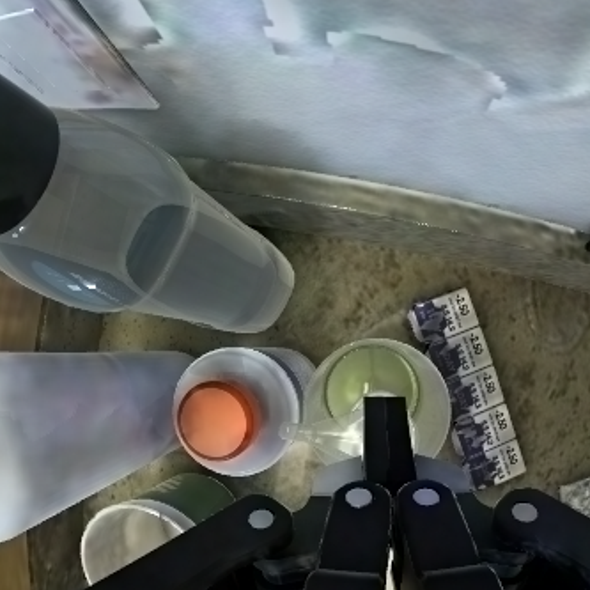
### How far from the camera would you say the clear bottle at (155, 236) is? A rough figure will do.
~15 centimetres

### How far from the camera would you say the blister strip at (475, 417) is? A rough figure will do.
~30 centimetres

### How far from the camera would you say the spot at pixel (411, 84) is? A rough figure will do.
~15 centimetres

### How far from the camera would you say the spot at pixel (160, 438) is? A rough figure will do.
~24 centimetres

### How far from the camera would you say the spot at pixel (323, 27) is? A rough figure will do.
~13 centimetres

### How far from the camera would you say the spot at pixel (77, 509) is? A rough figure will do.
~33 centimetres

### As seen in the photo, which lies farther from the camera: the spot at pixel (18, 220) or the spot at pixel (236, 378)?
The spot at pixel (236, 378)

### The spot at pixel (222, 179) — depth? A rough figure will do.
~27 centimetres

